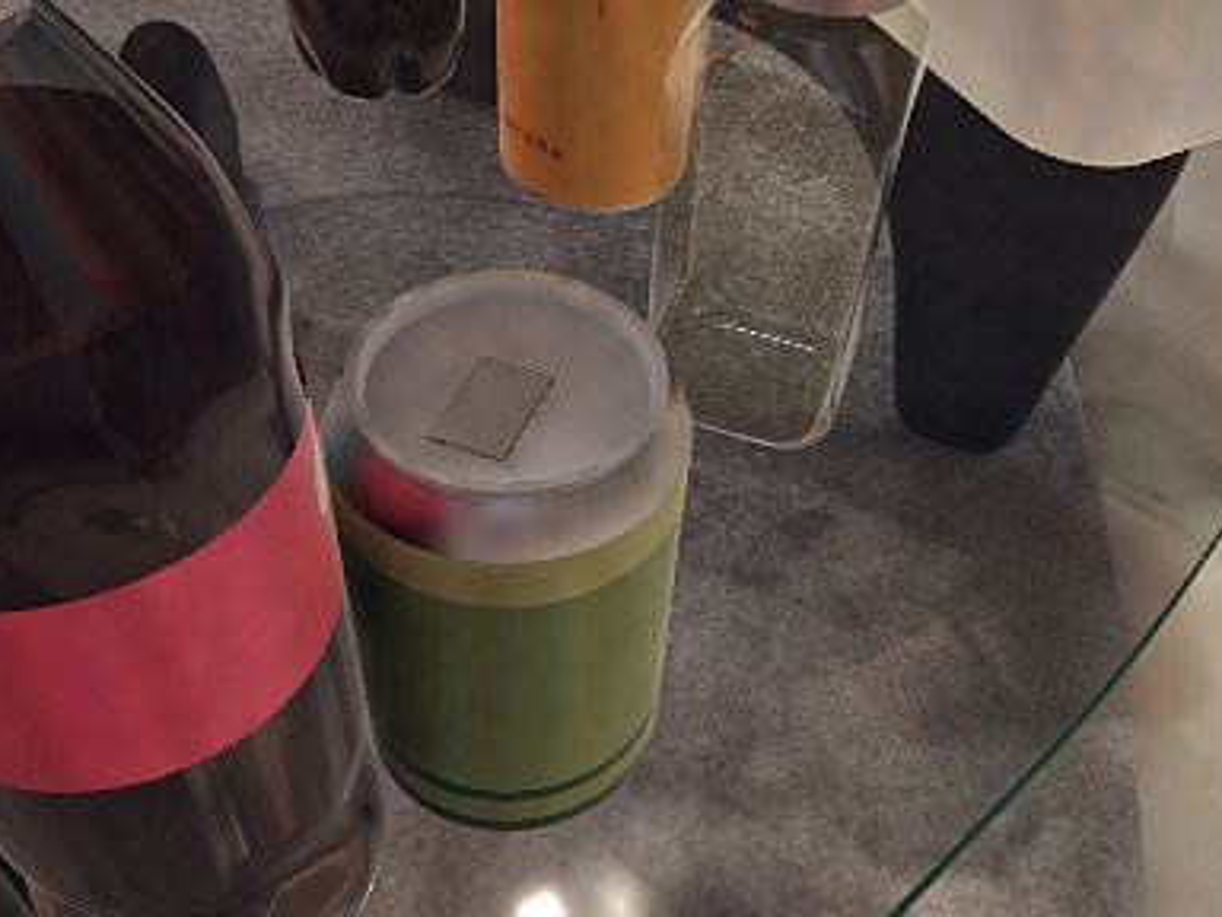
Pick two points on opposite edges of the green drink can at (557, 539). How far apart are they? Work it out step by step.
Actual size ≈ 6.3 cm
Edge pixels: (344, 579), (680, 517)
Apparent size = √((680 − 344)² + (579 − 517)²) = 342 px
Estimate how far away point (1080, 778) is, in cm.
75.8
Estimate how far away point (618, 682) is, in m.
0.254
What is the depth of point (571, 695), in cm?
24.5
